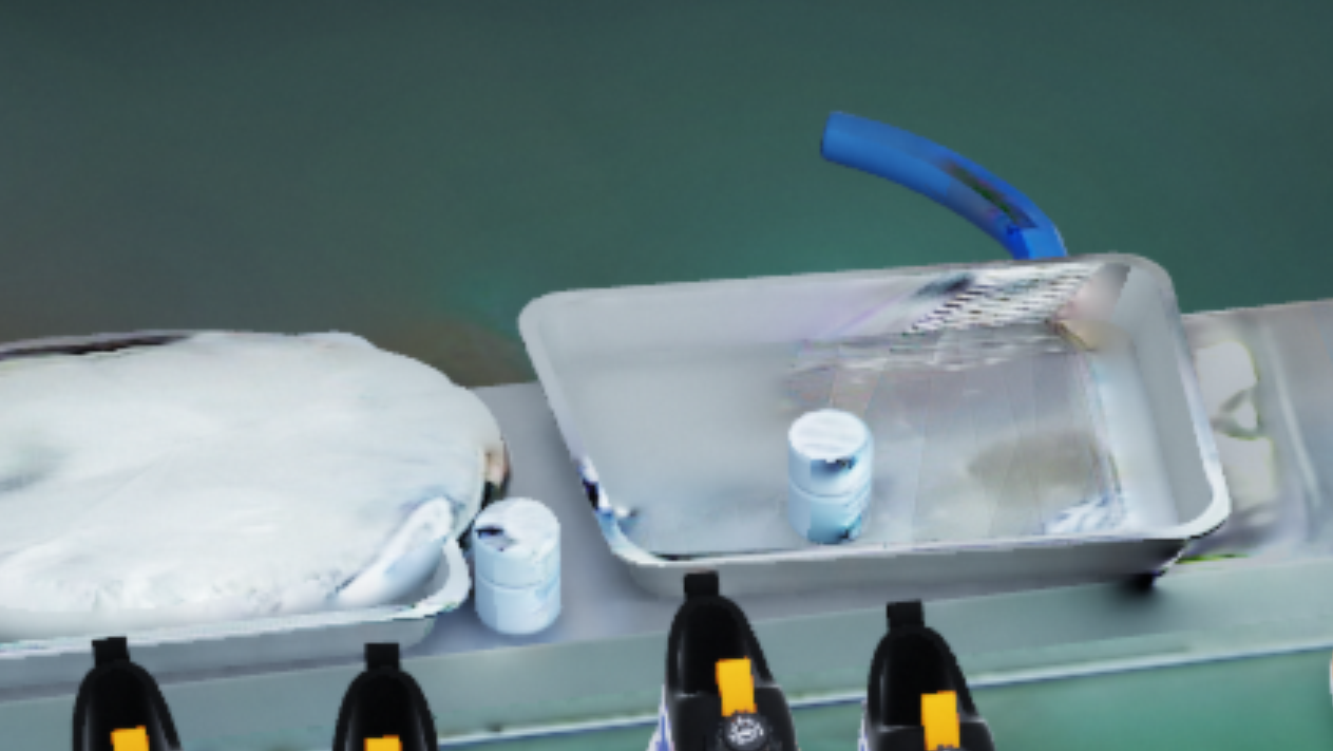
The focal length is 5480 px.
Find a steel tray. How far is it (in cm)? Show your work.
Pixel: (995, 400)
Endpoints: (566, 451), (1205, 407)
Size in the image = √((1205 − 566)² + (451 − 407)²) = 641 px
True size ≈ 37.1 cm
Distance from the camera = focal length × true size ÷ size in the image = 5480 × 37.1 ÷ 641 = 317.2 cm
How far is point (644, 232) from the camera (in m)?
4.56
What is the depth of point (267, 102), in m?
4.70
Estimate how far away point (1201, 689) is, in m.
3.10
